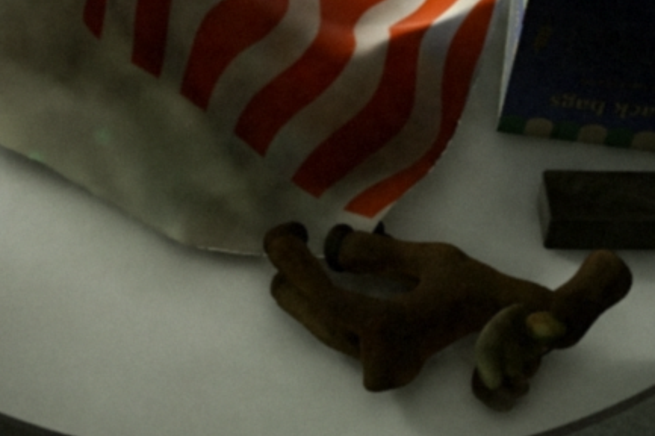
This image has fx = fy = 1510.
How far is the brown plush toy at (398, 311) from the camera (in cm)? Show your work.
Real span ≈ 20.5 cm
Opposite edges: (272, 295), (583, 335)
Apparent span = √((583 − 272)² + (335 − 295)²) = 314 px
Depth = focal length × real span ÷ apparent span = 1510 × 20.5 ÷ 314 = 98.6 cm
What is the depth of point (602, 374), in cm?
100.2
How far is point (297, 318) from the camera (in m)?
0.991
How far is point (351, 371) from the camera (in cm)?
98.7
